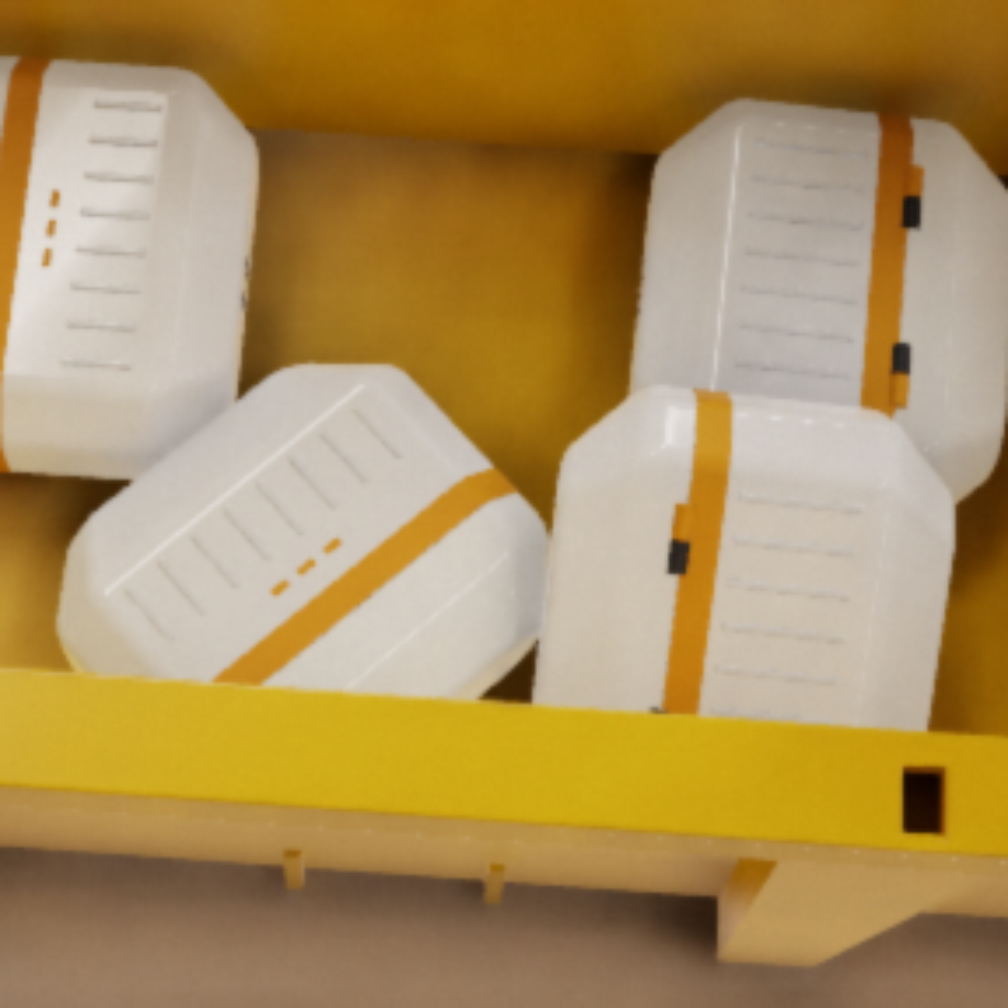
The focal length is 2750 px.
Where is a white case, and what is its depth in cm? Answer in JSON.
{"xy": [50, 327], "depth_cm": 31.6}
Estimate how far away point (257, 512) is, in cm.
30.8
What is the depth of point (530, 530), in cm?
31.1
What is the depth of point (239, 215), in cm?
32.5
